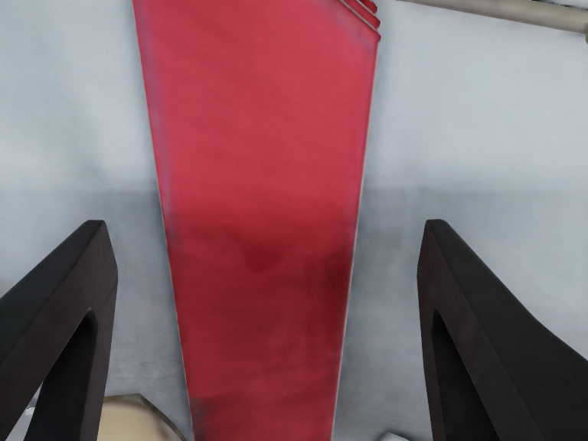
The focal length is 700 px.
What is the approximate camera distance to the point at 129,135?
0.121 meters

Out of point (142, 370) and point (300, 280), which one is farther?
point (142, 370)

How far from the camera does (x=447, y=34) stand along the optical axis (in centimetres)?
10.8

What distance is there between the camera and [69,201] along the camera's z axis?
0.131 metres

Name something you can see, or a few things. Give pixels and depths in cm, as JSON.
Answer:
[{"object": "red strips", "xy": [355, 5], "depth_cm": 9.4}]

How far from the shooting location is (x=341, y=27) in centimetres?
9.4

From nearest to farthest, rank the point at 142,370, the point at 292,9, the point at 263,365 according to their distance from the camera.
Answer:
1. the point at 292,9
2. the point at 263,365
3. the point at 142,370

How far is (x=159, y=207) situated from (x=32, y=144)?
0.082ft

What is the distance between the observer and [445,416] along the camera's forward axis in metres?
0.106

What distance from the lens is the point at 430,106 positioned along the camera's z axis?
117 millimetres

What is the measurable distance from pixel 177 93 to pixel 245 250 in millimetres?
33

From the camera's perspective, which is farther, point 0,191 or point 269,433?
point 269,433

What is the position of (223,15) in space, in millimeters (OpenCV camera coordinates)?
(-9, -27, 93)

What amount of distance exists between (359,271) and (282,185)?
0.039 m

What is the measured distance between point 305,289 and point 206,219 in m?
0.024

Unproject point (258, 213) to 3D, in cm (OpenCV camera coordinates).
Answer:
(-0.6, -0.1, 11.7)

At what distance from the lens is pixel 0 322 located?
0.086 m

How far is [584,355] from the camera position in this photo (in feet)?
0.540
